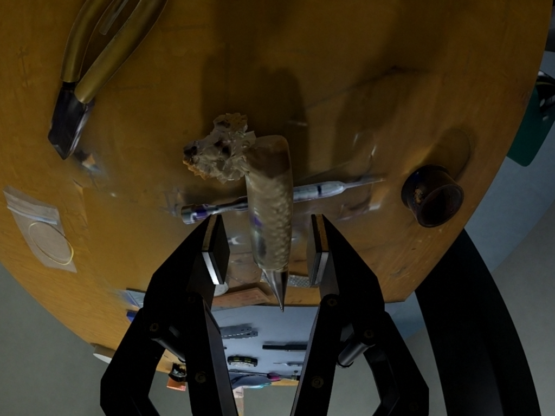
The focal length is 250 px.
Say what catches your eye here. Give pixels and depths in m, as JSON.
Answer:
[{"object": "black hollow cylinder", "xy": [412, 194], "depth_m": 0.120}, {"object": "tweezers", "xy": [248, 333], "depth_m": 0.252}, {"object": "clear zip bag", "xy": [42, 239], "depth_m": 0.159}, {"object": "dark grey precision screwdriver", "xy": [288, 348], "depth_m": 0.278}, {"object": "awl", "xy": [226, 153], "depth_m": 0.091}, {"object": "plastic ruler", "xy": [248, 295], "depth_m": 0.194}]

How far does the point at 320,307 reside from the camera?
0.239ft

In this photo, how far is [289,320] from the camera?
235 mm

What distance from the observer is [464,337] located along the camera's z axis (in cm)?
34.8

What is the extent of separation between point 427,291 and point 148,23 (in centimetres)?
65.4

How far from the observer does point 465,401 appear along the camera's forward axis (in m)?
0.27

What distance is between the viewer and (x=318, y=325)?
0.224 ft

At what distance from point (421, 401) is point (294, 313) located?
181 mm

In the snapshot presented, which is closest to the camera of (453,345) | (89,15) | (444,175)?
(89,15)

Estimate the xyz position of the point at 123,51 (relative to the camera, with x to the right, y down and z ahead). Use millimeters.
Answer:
(-60, -61, 70)

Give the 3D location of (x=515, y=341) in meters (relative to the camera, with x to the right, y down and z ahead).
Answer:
(0.492, 0.276, 0.286)

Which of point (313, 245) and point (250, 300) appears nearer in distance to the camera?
point (313, 245)

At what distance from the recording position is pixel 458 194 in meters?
0.11

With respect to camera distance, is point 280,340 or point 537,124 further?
point 537,124

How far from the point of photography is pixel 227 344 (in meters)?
0.29

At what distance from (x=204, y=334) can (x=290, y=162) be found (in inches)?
2.98

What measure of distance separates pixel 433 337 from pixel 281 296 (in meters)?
0.52

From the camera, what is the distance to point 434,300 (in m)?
0.47
